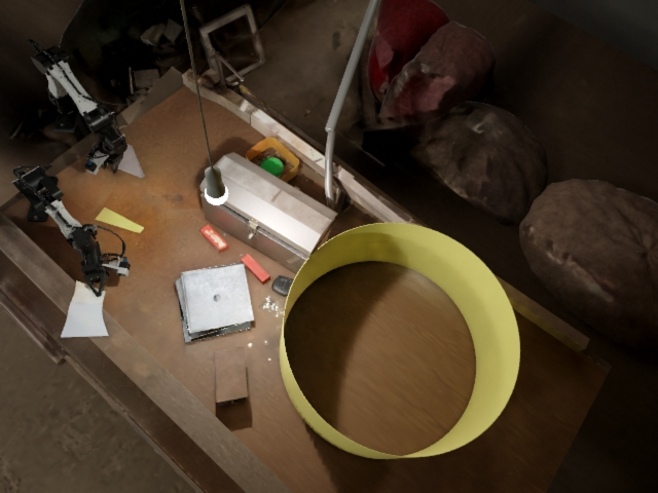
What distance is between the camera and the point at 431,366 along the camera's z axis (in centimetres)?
172.7

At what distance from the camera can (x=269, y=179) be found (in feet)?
5.53

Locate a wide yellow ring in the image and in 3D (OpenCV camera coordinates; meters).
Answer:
[496,361], at (0.569, 0.390, 1.592)

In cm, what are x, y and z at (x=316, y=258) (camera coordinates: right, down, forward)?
(-4.3, 4.0, 157.6)

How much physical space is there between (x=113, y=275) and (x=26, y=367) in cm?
93.3

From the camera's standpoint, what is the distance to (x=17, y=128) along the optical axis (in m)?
2.77

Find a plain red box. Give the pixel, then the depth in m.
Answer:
(253, 266), 1.769 m

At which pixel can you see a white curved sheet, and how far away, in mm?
[83,317], 1552 mm

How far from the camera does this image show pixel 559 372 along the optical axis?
1777 millimetres

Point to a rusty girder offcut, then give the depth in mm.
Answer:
[230, 386], 1515 mm

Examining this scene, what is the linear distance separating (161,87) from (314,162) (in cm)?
80.8

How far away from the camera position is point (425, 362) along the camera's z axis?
5.678 feet

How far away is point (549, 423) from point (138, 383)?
1433 mm

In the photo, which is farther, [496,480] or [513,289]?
[513,289]

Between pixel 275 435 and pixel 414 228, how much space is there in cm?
84.4

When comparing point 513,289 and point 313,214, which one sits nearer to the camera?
point 313,214

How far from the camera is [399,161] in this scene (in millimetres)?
2928

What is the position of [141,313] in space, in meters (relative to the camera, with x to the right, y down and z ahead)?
(-0.674, 0.242, 1.680)

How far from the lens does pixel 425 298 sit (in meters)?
1.84

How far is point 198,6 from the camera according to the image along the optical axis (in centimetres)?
277.4

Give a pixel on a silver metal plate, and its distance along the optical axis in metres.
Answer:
[203, 319], 1.668 metres

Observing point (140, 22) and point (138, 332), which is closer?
point (138, 332)
